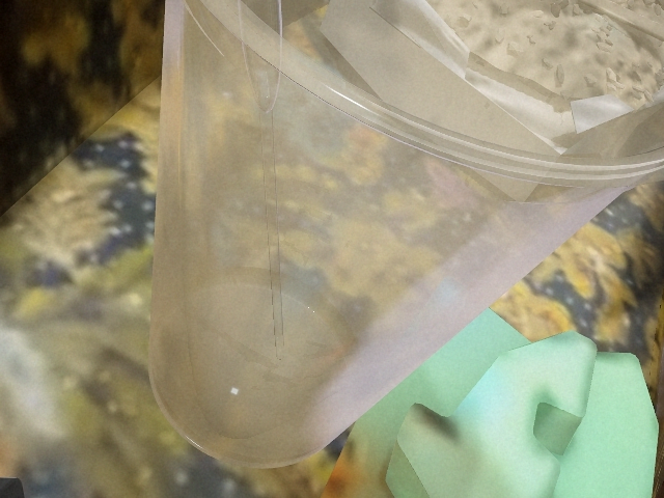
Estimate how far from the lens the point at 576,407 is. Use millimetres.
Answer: Roughly 192 millimetres
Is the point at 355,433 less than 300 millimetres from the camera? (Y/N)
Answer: Y
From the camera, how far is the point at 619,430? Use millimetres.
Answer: Roughly 213 millimetres
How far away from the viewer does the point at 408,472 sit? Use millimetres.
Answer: Roughly 170 millimetres
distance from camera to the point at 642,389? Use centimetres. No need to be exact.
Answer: Roughly 23 centimetres
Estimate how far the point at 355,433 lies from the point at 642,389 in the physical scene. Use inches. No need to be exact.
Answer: Roughly 4 inches
